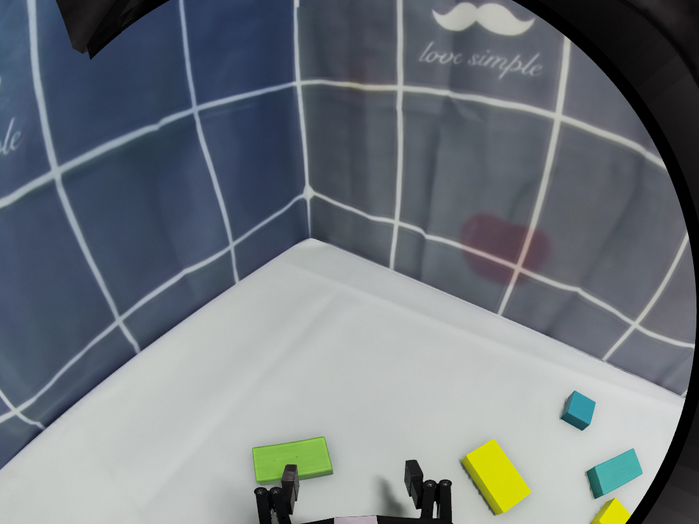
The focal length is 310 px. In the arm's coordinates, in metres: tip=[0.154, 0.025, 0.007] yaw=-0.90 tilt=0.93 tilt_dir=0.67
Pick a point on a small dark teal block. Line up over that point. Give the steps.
Small dark teal block: pixel (579, 403)
Going straight down, the gripper lands at: (351, 490)
Error right in the picture: about 0.225 m
Error up in the picture: about 0.034 m
Picture right, in the arm's axes = (cos(yaw), sin(yaw)) = (cos(-0.90), sin(-0.90)) = (0.622, -0.783)
Picture up, in the arm's axes = (-sin(yaw), cos(yaw)) = (0.783, 0.622)
Move = error right * picture right + error up * picture up = 0.225 * (0.622, -0.783) + 0.034 * (0.783, 0.622) = (0.167, -0.155) m
Goal = tip + move = (0.154, 0.025) + (0.167, -0.155) = (0.321, -0.130) m
Distance to move = sqrt(0.167^2 + (-0.155)^2) = 0.228 m
Lined up before moving (within 0.02 m)? 0.228 >= 0.02, so no
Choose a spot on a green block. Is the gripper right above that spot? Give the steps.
Green block: pixel (306, 451)
Going straight down, the gripper lands at: (351, 490)
Error right in the picture: about -0.034 m
Error up in the picture: about 0.031 m
Picture right, in the arm's axes = (cos(yaw), sin(yaw)) = (cos(-0.90), sin(-0.90)) = (0.622, -0.783)
Picture up, in the arm's axes = (-sin(yaw), cos(yaw)) = (0.783, 0.622)
Move = error right * picture right + error up * picture up = -0.034 * (0.622, -0.783) + 0.031 * (0.783, 0.622) = (0.003, 0.046) m
Goal = tip + move = (0.154, 0.025) + (0.003, 0.046) = (0.157, 0.071) m
Distance to move = sqrt(0.003^2 + 0.046^2) = 0.046 m
Lined up (within 0.02 m)? 0.046 >= 0.02, so no
